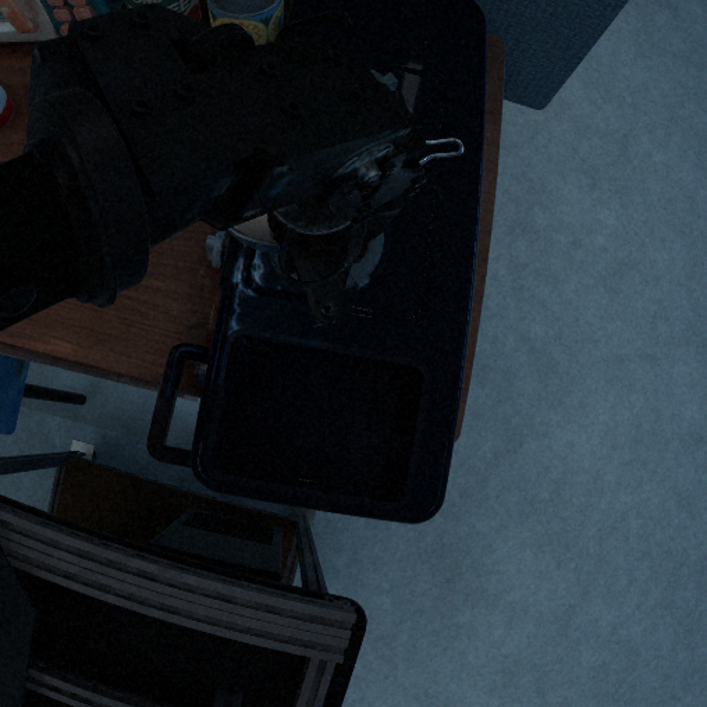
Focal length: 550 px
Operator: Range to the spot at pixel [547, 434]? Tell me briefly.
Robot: Roughly 1.140 m.
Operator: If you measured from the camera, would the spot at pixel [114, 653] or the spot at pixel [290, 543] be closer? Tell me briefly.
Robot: The closer one is the spot at pixel [114, 653].
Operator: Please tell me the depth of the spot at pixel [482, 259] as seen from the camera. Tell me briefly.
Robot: 0.431 m, roughly.
